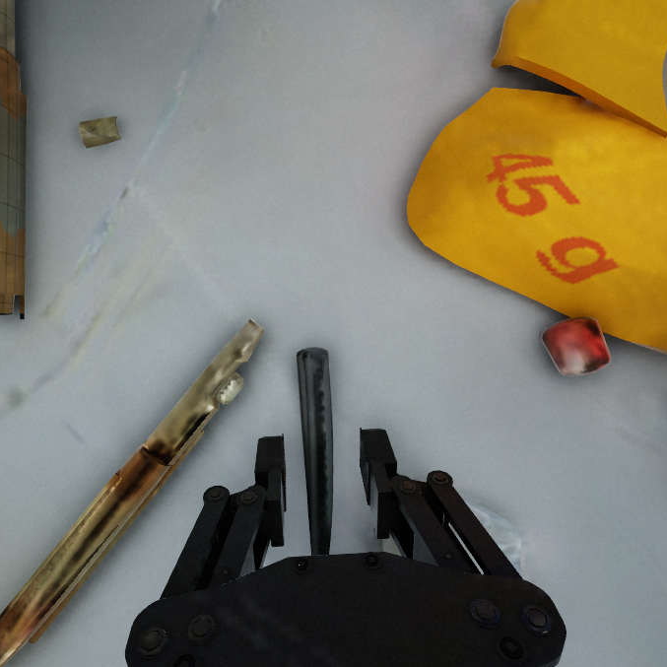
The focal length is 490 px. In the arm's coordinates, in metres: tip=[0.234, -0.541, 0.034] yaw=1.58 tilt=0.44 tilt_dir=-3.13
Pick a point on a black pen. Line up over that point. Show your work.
Black pen: at (321, 485)
Going straight down, the gripper lands at: (319, 432)
Gap right in the image ≈ 0.000 m
Gap up in the image ≈ -0.021 m
Image right, in the arm's axes = (cos(yaw), sin(yaw)) = (cos(1.58), sin(1.58)) = (-0.009, 1.000)
Image up, in the arm's axes = (-sin(yaw), cos(yaw)) = (-1.000, -0.009)
Move = gap right × image right + gap up × image up = 0.000 × (-0.009, 1.000) + (-0.021) × (-1.000, -0.009) = (0.021, 0.000) m
Target = tip + move = (0.234, -0.541) + (0.021, 0.000) = (0.255, -0.541) m
Length of the move = √(0.021² + 0.000²) = 0.021 m
Lined up already (within 0.02 m)? 0.021 ≥ 0.02, so no
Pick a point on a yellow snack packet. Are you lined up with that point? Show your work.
Yellow snack packet: at (557, 198)
Going straight down, the gripper lands at: (319, 432)
Gap right in the image ≈ 0.092 m
Gap up in the image ≈ 0.082 m
Image right, in the arm's axes = (cos(yaw), sin(yaw)) = (cos(1.58), sin(1.58)) = (-0.009, 1.000)
Image up, in the arm's axes = (-sin(yaw), cos(yaw)) = (-1.000, -0.009)
Move = gap right × image right + gap up × image up = 0.092 × (-0.009, 1.000) + 0.082 × (-1.000, -0.009) = (-0.083, 0.091) m
Target = tip + move = (0.234, -0.541) + (-0.083, 0.091) = (0.151, -0.450) m
Length of the move = √((-0.083)² + 0.091²) = 0.123 m
Lined up (within 0.02 m)? 0.123 ≥ 0.02, so no
